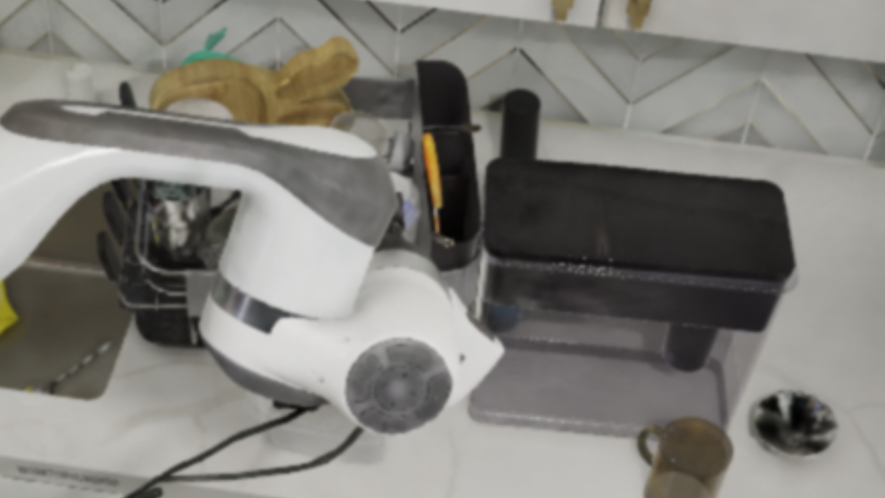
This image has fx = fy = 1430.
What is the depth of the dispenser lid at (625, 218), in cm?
131.8
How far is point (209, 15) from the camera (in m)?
1.784
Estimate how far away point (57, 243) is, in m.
1.899
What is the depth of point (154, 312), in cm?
155.7
